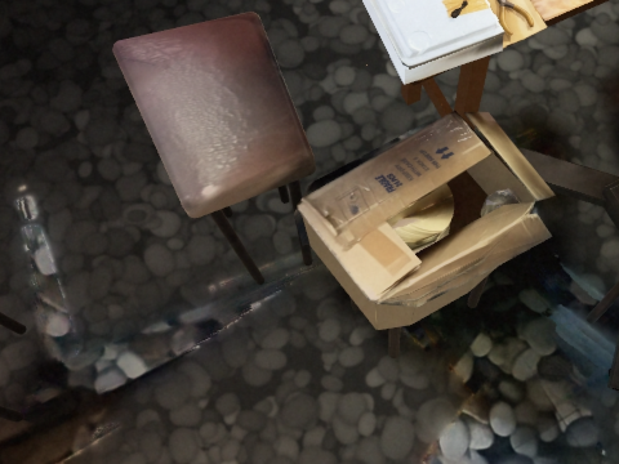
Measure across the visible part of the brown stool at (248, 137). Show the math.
Actual size ≈ 26.4 cm
Endpoints: (167, 171), (298, 118)
Size in pixels = sqrt((298 - 167)^2 + (171 - 118)^2) = 141 px
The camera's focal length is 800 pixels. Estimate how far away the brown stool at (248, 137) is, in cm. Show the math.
Distance from the camera = focal length * actual size / size in pixels = 800 * 26.4 / 141 = 149.8 cm
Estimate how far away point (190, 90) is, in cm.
155.6
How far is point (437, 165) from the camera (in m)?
1.579
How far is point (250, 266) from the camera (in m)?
2.055
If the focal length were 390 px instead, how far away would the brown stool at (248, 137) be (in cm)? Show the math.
Distance from the camera = focal length * actual size / size in pixels = 390 * 26.4 / 141 = 73.0 cm
